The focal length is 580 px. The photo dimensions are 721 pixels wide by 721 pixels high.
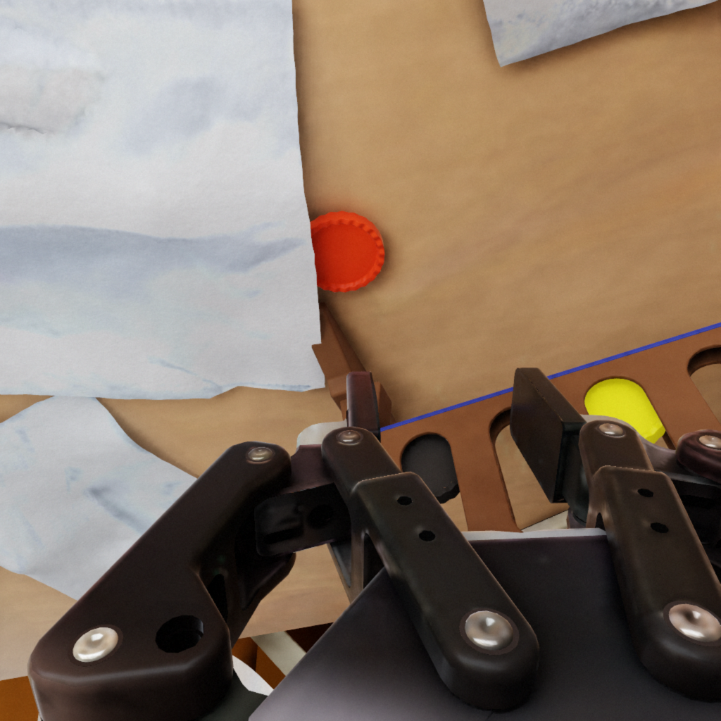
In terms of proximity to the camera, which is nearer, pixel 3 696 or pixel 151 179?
pixel 151 179

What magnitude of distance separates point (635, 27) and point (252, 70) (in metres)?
0.116

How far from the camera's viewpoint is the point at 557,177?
207 mm

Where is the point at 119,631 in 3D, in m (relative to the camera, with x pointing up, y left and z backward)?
(-0.034, 0.031, -0.074)

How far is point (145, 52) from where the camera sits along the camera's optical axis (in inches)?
6.47

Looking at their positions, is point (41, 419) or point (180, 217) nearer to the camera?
point (180, 217)

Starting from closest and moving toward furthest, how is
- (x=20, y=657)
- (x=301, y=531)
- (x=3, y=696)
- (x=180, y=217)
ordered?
(x=301, y=531) < (x=180, y=217) < (x=20, y=657) < (x=3, y=696)

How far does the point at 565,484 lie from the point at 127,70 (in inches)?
6.45

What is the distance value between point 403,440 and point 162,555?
0.142 m

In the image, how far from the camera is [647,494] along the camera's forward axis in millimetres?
95

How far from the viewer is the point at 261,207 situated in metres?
0.190

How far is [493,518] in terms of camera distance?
0.186 m

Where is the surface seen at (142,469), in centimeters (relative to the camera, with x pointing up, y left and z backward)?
(-5.8, 11.6, -30.7)

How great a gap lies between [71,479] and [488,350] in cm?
22.8

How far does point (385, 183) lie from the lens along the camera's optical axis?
205mm

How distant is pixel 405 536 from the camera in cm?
8.5

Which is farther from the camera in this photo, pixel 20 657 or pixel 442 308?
pixel 20 657

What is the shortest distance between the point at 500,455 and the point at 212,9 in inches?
9.93

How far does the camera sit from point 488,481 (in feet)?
0.642

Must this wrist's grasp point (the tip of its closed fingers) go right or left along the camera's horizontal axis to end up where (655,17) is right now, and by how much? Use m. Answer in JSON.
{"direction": "right", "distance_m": 0.065}

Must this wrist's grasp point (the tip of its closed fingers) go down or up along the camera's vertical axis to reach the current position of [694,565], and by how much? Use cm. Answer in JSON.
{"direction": "down", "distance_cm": 1.7}

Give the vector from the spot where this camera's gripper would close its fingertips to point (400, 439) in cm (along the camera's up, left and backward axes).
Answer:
(-2.0, 0.8, -5.3)

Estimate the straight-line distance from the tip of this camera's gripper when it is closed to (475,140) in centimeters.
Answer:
9.1

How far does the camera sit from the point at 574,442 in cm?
12.9

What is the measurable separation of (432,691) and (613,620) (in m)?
0.028

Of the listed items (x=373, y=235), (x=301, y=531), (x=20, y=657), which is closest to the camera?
(x=301, y=531)

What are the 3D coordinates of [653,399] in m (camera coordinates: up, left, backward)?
(-0.013, -0.097, -0.191)
